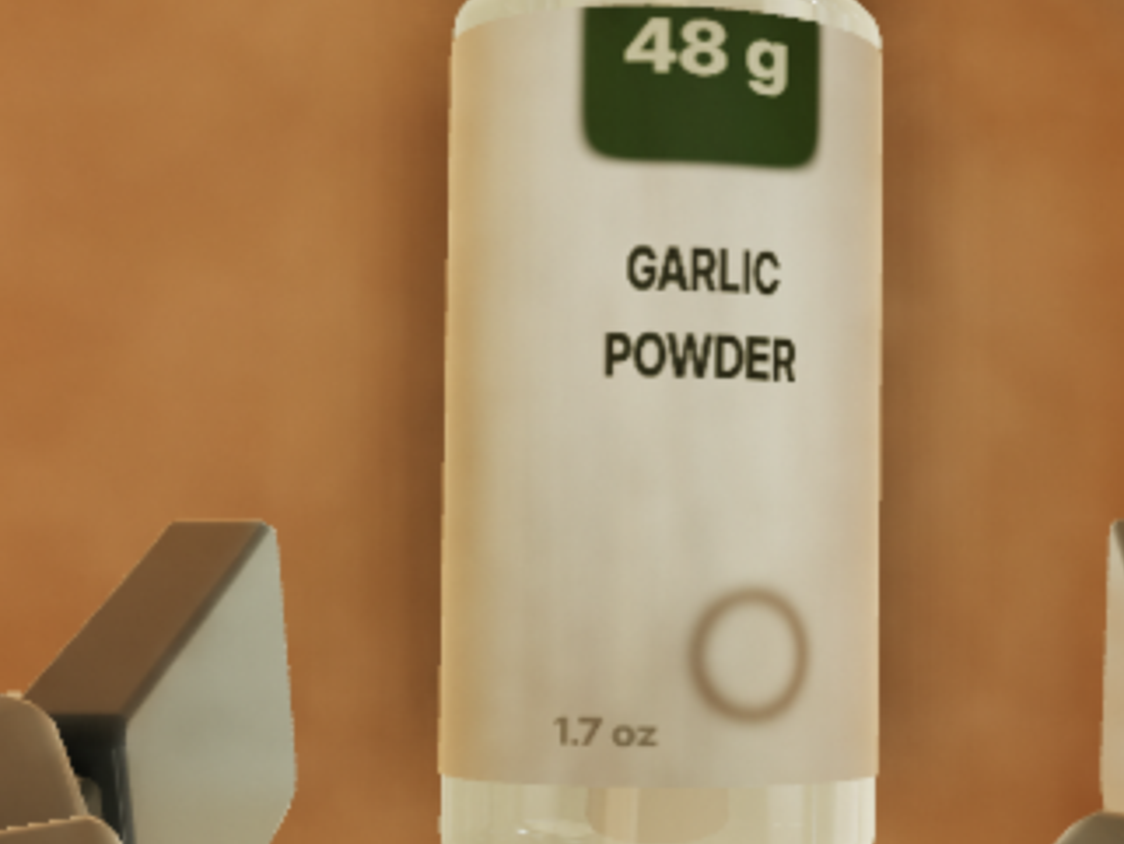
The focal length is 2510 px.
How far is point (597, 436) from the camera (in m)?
0.230
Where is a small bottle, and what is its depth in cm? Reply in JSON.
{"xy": [705, 218], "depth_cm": 23.2}
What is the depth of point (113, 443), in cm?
26.7
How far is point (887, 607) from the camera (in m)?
0.273
